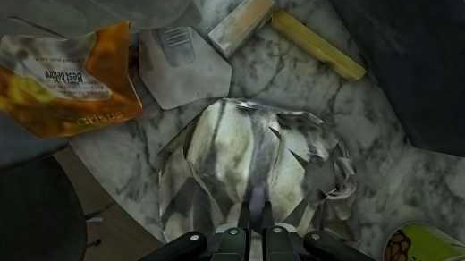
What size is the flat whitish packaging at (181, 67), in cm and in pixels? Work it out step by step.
Real span ~ 10.0 cm
Edges: (139, 70), (228, 64)
Apparent span = sqrt((228 - 139)**2 + (70 - 64)**2) = 89 px
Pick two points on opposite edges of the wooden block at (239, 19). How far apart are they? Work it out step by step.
Real span ~ 3.4 cm
Edges: (232, 11), (253, 33)
Apparent span = sqrt((253 - 232)**2 + (33 - 11)**2) = 30 px
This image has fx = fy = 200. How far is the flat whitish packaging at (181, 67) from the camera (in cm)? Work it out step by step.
Depth = focal length * real span / apparent span = 200 * 10.0 / 89 = 22.5 cm
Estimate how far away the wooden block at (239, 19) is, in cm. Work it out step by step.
Depth = focal length * real span / apparent span = 200 * 3.4 / 30 = 22.7 cm
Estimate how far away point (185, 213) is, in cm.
20.5
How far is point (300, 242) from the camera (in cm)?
10.1
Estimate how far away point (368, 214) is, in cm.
23.3
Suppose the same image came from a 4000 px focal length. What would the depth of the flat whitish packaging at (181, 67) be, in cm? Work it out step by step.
Depth = focal length * real span / apparent span = 4000 * 10.0 / 89 = 449.4 cm
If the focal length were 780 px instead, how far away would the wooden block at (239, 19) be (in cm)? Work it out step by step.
Depth = focal length * real span / apparent span = 780 * 3.4 / 30 = 88.4 cm
